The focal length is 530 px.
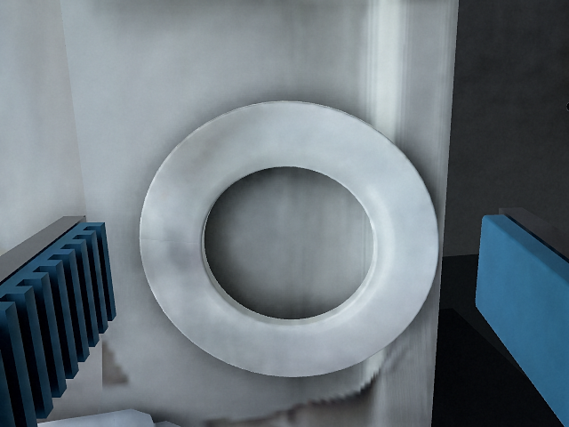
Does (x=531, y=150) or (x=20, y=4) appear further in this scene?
(x=531, y=150)

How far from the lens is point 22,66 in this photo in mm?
86

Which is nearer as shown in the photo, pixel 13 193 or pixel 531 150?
pixel 13 193

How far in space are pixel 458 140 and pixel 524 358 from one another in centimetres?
55.4

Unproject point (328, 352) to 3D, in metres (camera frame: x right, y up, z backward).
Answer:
(0.008, -0.025, -0.098)

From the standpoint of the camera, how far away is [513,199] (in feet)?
2.04

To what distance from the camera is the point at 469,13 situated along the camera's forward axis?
0.55m

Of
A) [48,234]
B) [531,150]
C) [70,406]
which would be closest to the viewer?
[48,234]

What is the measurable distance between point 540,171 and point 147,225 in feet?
2.02

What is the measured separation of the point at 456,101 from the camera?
1.892 ft

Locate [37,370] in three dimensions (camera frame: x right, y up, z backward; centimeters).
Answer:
(-2.8, -1.8, -6.1)

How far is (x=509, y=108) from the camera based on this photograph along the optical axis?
1.932 ft

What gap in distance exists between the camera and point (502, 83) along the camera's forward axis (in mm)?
580

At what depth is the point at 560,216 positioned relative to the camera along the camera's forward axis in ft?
2.09

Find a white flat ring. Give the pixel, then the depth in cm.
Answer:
[204, 306], 9.6 cm

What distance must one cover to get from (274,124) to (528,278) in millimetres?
44

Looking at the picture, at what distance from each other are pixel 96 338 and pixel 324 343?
1.58 inches

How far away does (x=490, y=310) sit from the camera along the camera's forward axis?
0.08 m
